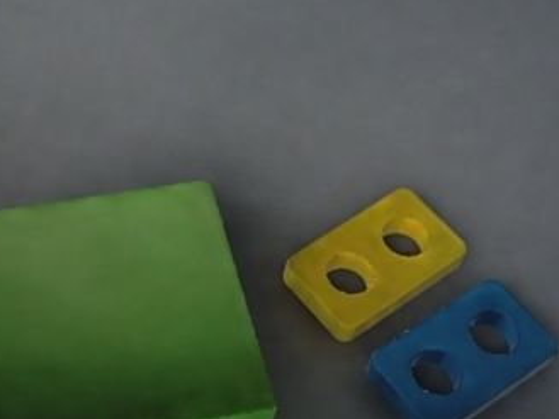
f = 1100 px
Input: How wide is the yellow block at (439, 250) where the fingers would close on it? No need to be exact.
Output: About 3 cm.
Input: Need the closer of the blue block at (434, 411) and the green cube at (41, 345) to the camera.
Output: The green cube.
Input: Tell me how wide the blue block at (434, 411) is. No need to be exact.
Output: About 3 cm.
